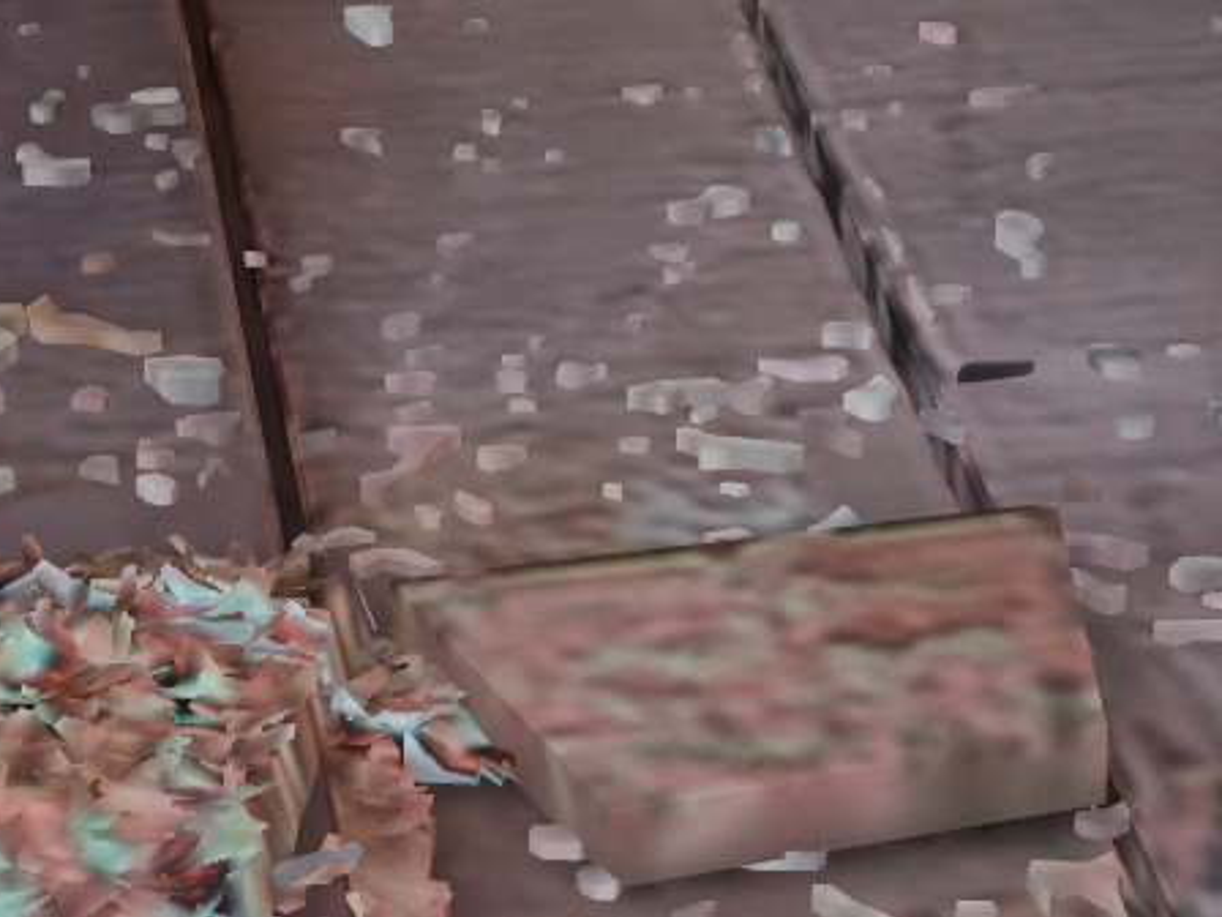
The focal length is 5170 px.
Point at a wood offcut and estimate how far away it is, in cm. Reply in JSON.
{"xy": [906, 645], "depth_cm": 43.7}
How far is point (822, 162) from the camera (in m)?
0.56
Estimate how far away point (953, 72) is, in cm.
57.7
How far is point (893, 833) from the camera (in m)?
0.42
